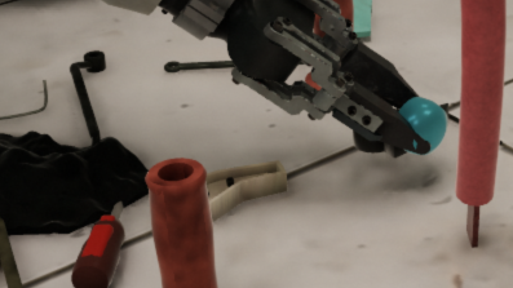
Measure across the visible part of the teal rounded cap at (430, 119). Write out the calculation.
Real size ≈ 2.9 cm
Edges: (415, 96), (443, 138)
Size in pixels = sqrt((443 - 415)^2 + (138 - 96)^2) = 50 px
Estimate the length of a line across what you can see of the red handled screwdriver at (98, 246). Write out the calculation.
Real size ≈ 1.9 cm
Edges: (86, 241), (119, 255)
Size in pixels = sqrt((119 - 86)^2 + (255 - 241)^2) = 36 px
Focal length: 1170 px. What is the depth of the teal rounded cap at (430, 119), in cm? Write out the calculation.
Depth = focal length * real size / size in pixels = 1170 * 2.9 / 50 = 67.9 cm
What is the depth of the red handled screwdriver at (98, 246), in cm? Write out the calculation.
Depth = focal length * real size / size in pixels = 1170 * 1.9 / 36 = 61.8 cm
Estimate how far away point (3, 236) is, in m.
0.63
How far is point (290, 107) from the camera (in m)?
0.63
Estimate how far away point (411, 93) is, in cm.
69.4
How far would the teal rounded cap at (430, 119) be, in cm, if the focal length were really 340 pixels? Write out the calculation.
Depth = focal length * real size / size in pixels = 340 * 2.9 / 50 = 19.7 cm
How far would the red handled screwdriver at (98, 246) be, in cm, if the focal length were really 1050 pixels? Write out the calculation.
Depth = focal length * real size / size in pixels = 1050 * 1.9 / 36 = 55.4 cm
